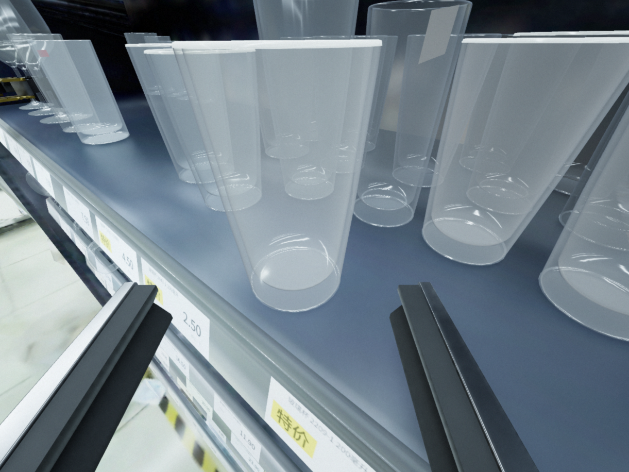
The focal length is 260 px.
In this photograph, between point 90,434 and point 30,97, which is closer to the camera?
point 90,434

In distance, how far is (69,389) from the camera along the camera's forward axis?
2.66 inches

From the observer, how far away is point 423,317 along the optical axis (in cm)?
8.6

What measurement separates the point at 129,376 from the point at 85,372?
0.053 ft

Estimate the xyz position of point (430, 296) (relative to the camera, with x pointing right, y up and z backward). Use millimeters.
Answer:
(41, -21, -92)

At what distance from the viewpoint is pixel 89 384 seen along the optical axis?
69 millimetres

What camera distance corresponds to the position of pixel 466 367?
7.2 centimetres

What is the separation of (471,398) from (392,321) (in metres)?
0.041

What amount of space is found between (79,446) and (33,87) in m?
0.689

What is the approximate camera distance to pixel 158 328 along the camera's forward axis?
0.100 m

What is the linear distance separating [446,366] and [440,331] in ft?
0.035

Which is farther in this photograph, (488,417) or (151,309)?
(151,309)

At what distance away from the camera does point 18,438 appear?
5.9cm

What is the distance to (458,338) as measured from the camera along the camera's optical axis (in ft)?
0.259

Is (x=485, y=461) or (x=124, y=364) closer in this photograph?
(x=485, y=461)

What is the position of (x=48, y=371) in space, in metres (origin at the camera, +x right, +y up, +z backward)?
(-0.072, -0.037, -0.070)

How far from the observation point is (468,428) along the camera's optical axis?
0.061 meters

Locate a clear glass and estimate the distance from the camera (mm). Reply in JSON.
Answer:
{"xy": [269, 132], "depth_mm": 86}
